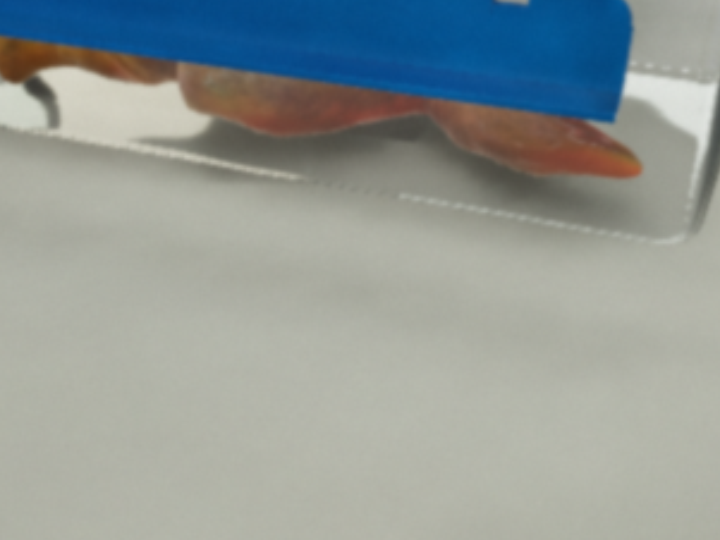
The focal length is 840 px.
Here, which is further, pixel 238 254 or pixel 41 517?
pixel 238 254

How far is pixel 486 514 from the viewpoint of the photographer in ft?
0.316

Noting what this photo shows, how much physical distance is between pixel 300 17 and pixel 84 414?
2.83 inches

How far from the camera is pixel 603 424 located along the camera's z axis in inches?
4.32

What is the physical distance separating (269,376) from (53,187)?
0.266 feet

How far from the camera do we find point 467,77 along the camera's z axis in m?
0.132

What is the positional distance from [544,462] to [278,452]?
3.3 centimetres

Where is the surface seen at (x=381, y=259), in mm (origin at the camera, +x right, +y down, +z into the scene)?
(4, -2, 149)

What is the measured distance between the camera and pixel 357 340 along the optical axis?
12.7 centimetres

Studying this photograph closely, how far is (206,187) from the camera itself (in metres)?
0.176

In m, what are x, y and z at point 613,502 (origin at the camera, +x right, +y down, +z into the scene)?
(0.030, 0.028, 0.097)

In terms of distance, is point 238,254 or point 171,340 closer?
point 171,340

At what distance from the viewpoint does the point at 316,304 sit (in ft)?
0.447

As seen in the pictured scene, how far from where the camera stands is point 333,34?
140 mm

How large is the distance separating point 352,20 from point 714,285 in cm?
7.5

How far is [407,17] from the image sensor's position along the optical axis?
13.4 cm

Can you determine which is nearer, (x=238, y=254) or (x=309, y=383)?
(x=309, y=383)

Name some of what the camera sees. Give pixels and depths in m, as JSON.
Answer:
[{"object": "clear food container", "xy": [290, 8], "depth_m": 0.141}]
